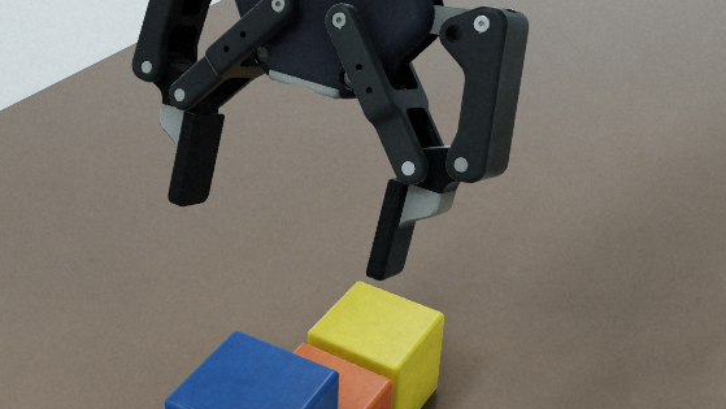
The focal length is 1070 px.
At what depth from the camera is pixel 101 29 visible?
0.917m

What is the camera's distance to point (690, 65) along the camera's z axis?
884 millimetres

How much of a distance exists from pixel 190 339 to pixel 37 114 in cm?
28.8

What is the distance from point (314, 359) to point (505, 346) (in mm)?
134

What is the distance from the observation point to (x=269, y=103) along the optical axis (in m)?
0.809

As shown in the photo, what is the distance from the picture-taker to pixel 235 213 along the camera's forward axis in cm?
68.3

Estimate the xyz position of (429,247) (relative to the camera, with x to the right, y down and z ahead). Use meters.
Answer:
(0.040, 0.026, 0.660)

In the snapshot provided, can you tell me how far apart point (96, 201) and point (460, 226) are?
0.235 m

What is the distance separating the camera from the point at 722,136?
2.584 ft

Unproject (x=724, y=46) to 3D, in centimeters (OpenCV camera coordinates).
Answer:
(29.9, -13.2, 91.7)

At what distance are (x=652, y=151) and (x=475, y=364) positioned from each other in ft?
0.885

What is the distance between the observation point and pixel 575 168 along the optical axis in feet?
2.443

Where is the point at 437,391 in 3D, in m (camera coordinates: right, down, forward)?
(0.038, 0.096, 0.554)

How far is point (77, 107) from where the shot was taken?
2.605ft

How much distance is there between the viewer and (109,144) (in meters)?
0.749

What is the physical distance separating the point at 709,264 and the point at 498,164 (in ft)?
1.072

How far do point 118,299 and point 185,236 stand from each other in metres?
0.070

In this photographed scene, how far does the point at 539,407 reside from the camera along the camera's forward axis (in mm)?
549
